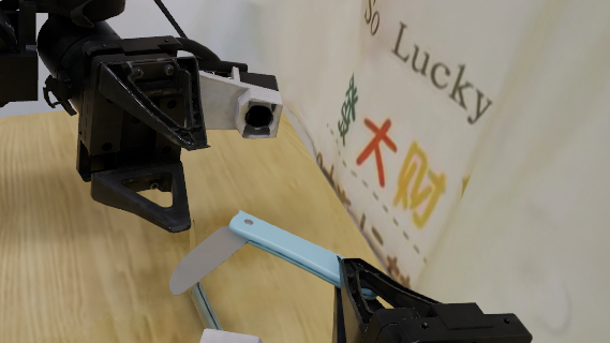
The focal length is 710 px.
The light blue folding knife at x=183, y=277 lies at roughly 356 mm from the camera.
Between pixel x=15, y=86 and pixel x=274, y=253, the object deeper in the scene is pixel x=15, y=86.
The camera sees pixel x=40, y=131 at a depth of 760 mm.
From the viewpoint of this photo, pixel x=240, y=309 is 579 mm away.
Between pixel x=367, y=248 and pixel x=108, y=129, the lens is nearest to pixel x=108, y=129.
Pixel x=266, y=281 sits 605 mm from the camera.
